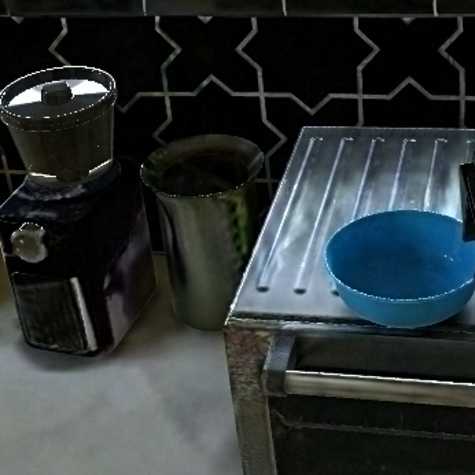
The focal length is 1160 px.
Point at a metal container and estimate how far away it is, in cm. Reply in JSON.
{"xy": [197, 261], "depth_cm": 120.9}
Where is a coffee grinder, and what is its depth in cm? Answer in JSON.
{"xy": [62, 258], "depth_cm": 117.0}
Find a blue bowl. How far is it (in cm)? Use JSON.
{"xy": [424, 251], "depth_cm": 88.3}
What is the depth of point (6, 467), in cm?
110.3
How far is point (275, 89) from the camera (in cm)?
125.0
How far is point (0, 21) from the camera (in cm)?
128.2
